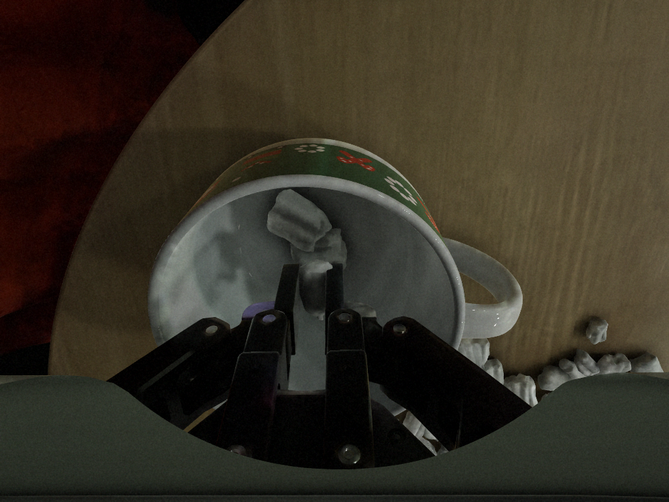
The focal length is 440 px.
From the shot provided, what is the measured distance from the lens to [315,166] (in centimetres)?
15.0

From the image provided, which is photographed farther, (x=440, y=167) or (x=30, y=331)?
(x=30, y=331)

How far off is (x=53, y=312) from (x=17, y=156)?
195 millimetres

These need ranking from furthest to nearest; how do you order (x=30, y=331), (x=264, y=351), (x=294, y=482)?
(x=30, y=331) > (x=264, y=351) > (x=294, y=482)

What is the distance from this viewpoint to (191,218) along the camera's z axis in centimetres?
14.8

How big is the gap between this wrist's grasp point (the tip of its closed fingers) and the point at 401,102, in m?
0.097

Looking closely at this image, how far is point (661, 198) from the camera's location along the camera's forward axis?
0.777 feet

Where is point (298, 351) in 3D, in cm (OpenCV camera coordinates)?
(-1.9, 5.4, 23.7)

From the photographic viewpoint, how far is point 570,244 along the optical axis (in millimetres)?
250

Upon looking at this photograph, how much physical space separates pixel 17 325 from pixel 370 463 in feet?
1.177

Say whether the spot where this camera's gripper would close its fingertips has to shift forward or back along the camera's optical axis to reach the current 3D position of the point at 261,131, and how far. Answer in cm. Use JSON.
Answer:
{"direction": "forward", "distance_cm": 2.5}

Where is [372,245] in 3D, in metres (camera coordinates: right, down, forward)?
(0.021, -0.003, 0.243)

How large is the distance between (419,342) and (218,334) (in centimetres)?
6.5

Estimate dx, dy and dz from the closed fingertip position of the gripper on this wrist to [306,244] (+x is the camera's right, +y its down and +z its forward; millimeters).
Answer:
(-5, -17, 23)

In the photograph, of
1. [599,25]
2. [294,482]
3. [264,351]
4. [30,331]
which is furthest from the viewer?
[30,331]

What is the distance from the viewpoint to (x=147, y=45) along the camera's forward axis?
11.29 inches

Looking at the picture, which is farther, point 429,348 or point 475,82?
point 475,82

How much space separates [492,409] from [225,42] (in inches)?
7.36

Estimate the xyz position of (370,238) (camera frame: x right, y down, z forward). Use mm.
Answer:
(20, -7, 241)

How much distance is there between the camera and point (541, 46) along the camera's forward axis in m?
0.204

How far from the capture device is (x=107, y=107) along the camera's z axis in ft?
0.842

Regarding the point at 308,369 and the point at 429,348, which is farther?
the point at 308,369

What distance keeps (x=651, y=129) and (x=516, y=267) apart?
9.4 cm

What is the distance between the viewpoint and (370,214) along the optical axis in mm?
234

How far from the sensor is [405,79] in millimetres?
211

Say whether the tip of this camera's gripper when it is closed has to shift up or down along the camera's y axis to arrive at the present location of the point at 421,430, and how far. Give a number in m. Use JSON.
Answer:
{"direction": "down", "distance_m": 0.110}

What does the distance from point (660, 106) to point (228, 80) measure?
209mm
